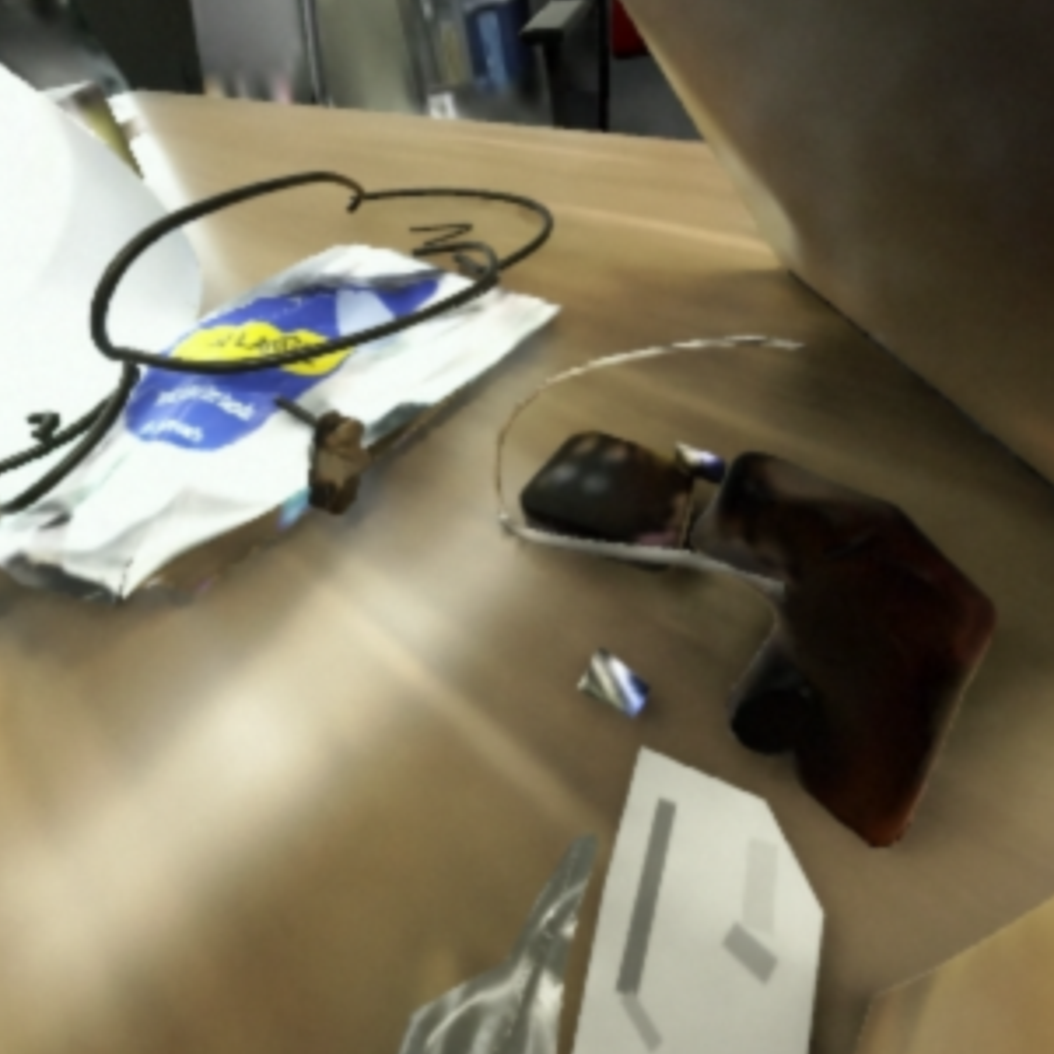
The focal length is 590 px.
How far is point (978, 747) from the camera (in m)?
0.16
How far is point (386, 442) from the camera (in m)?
0.27
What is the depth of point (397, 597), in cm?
22.1
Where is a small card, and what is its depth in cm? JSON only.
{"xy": [716, 919], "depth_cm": 13.8}
